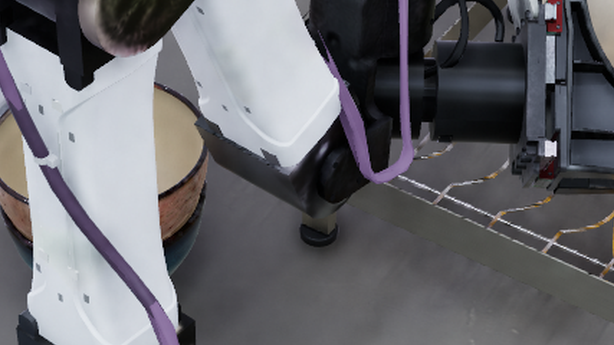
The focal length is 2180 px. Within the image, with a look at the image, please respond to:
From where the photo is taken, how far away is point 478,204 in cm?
138.9

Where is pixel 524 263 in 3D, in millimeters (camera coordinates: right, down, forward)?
(125, 53, 1257)

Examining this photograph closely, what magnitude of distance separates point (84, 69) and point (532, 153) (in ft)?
1.070

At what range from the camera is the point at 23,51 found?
3.206 ft

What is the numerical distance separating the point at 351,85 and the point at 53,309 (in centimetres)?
19.6

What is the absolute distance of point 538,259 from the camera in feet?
4.094

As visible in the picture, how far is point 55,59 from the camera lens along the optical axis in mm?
964

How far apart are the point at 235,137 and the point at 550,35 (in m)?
0.197

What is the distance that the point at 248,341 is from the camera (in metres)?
1.303

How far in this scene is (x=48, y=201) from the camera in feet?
3.379

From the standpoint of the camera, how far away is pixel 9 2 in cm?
97.2

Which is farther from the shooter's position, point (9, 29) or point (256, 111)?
point (256, 111)

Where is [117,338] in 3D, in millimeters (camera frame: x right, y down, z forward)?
(-93, 82, 1069)

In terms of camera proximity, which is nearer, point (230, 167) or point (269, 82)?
point (269, 82)

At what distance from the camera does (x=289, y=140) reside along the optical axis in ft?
3.656

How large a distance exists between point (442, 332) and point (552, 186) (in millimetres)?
132

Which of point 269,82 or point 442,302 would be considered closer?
point 269,82
